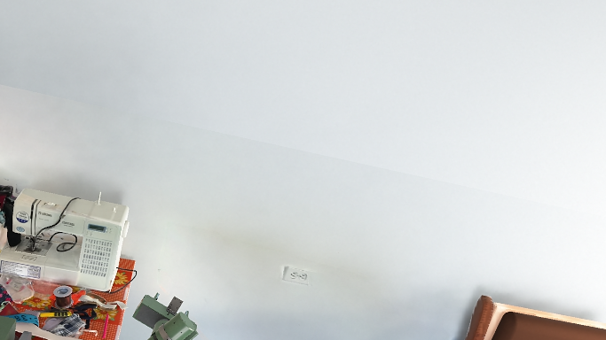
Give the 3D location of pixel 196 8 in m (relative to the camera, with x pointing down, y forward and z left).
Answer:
(-0.553, 2.234, 0.363)

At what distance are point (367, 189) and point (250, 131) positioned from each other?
52.0 cm

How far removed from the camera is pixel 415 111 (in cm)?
244.3

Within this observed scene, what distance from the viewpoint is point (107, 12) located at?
87.61 inches

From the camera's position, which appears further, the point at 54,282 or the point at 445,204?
the point at 445,204

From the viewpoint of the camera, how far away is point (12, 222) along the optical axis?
7.604 ft

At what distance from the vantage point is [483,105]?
2447mm

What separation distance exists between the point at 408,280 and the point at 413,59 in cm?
96.7

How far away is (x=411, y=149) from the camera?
8.239 feet

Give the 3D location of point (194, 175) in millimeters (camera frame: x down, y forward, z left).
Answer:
(22, 2513, 413)

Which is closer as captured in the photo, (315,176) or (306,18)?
(306,18)

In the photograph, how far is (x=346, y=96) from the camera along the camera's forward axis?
240.4cm

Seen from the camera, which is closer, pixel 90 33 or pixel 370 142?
pixel 90 33

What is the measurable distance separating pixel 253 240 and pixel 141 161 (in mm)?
546

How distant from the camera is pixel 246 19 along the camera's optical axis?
2260 mm

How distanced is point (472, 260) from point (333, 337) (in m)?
0.695

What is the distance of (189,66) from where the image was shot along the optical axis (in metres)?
2.323
